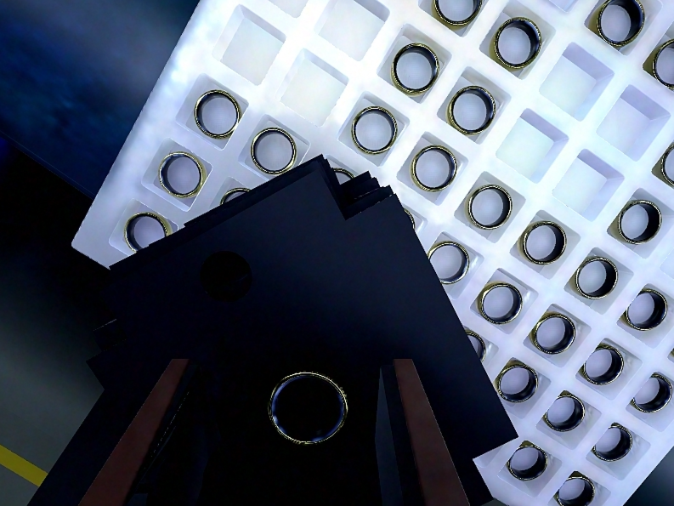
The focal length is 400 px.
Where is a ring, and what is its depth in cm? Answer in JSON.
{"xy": [325, 430], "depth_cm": 11.8}
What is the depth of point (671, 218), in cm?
20.8
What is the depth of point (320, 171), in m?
0.12
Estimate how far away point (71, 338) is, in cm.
102.6
